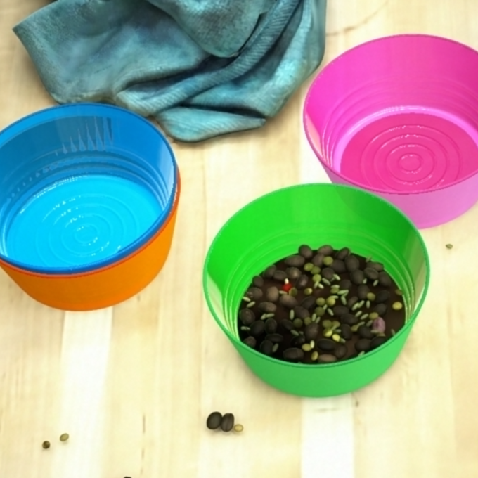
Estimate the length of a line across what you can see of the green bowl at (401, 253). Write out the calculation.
Actual size ~ 11.8 cm
Edges: (259, 196), (385, 370)
Apparent size = sqrt((385 - 259)**2 + (370 - 196)**2) = 215 px
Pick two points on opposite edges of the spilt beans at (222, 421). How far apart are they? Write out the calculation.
Actual size ~ 1.5 cm
Edges: (206, 419), (233, 423)
Apparent size = sqrt((233 - 206)**2 + (423 - 419)**2) = 27 px
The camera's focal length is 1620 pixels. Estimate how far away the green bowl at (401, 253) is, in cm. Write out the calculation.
Distance from the camera = focal length * actual size / apparent size = 1620 * 11.8 / 215 = 88.9 cm
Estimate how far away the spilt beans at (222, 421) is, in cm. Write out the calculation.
Distance from the camera = focal length * actual size / apparent size = 1620 * 1.5 / 27 = 90.0 cm
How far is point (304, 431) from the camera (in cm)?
84.2
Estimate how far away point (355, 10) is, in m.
1.021
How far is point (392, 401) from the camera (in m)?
0.847
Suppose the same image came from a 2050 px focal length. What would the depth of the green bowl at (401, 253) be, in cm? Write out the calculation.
Distance from the camera = focal length * actual size / apparent size = 2050 * 11.8 / 215 = 112.5 cm
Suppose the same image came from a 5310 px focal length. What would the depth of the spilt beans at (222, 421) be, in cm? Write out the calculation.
Distance from the camera = focal length * actual size / apparent size = 5310 * 1.5 / 27 = 295.0 cm
